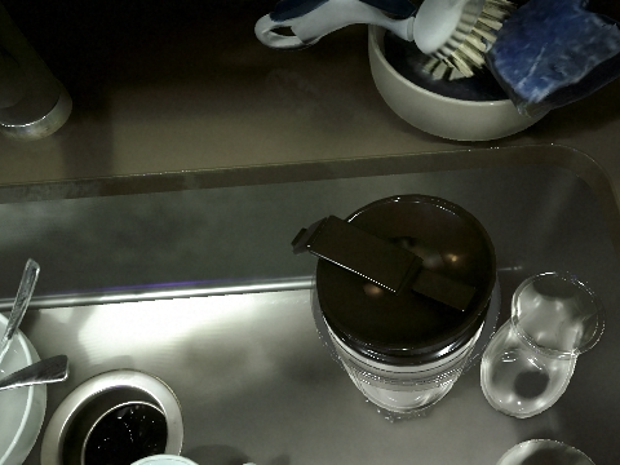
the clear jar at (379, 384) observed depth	33.2 centimetres
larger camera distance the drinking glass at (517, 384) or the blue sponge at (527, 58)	the drinking glass
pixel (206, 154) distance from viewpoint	38.6 centimetres
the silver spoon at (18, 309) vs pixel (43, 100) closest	pixel (43, 100)
